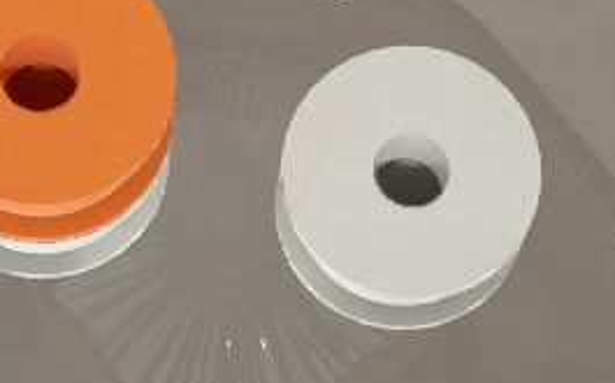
Q1. What distance separates the white bobbin at pixel (x=365, y=207) from the camera?
A1. 29.7 cm.

Q2. Find the distance between the white bobbin at pixel (x=365, y=207) and pixel (x=486, y=87).
A2. My estimate is 1.4 cm.

Q3. i need the depth for pixel (x=479, y=103)
A3. 30.0 cm.

